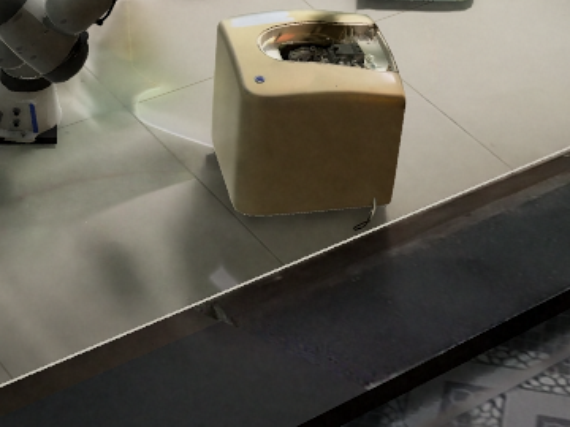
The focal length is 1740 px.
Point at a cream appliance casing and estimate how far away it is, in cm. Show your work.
Location: (296, 154)
Edge pixels: (301, 213), (314, 9)
Apparent span = √((314 - 301)² + (213 - 9)²) = 204 px
Physical span ≈ 42.1 cm
Depth = focal length × physical span / apparent span = 1740 × 42.1 / 204 = 359.1 cm
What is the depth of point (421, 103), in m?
3.963
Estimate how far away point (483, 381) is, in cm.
336.1
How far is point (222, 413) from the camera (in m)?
3.141
